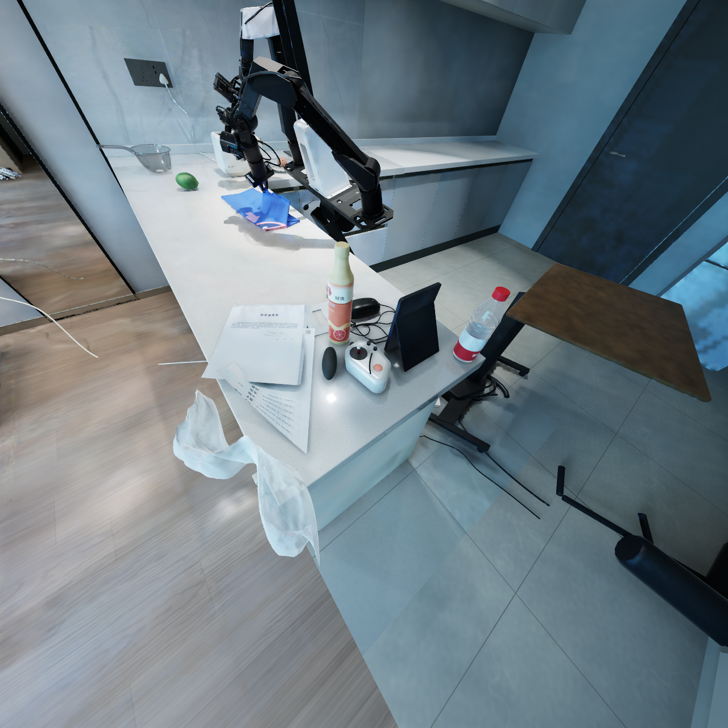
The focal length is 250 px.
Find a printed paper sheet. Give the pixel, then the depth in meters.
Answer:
(290,410), 0.517 meters

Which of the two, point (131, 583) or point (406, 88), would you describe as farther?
point (406, 88)

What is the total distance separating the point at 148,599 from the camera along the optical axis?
36.05 inches

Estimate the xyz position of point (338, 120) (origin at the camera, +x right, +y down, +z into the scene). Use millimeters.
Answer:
(-195, -1837, 1896)

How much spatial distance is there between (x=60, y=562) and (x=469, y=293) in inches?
116.33

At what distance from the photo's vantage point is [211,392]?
1460 millimetres

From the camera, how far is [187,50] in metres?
1.286

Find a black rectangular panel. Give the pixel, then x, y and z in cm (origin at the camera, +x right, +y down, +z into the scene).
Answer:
(417, 322), at (12.7, -10.0, 59.9)

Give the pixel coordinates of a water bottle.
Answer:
[479, 327]

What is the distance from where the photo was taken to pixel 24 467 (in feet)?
3.737

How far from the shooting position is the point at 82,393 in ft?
4.546

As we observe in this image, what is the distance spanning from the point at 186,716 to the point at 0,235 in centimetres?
229.5

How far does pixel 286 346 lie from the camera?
61.8 centimetres

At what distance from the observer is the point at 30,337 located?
1.585 meters

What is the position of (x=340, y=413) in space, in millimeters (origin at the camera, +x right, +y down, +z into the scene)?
(-49, 104, 530)

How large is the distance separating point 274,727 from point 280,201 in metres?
1.802

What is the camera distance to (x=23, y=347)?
153.3 cm

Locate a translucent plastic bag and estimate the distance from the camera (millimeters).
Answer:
(214,455), 375 millimeters

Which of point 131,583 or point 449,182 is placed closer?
point 131,583

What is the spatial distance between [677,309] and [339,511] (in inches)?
69.64

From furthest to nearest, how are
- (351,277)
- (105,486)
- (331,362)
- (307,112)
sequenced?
(105,486) → (307,112) → (331,362) → (351,277)
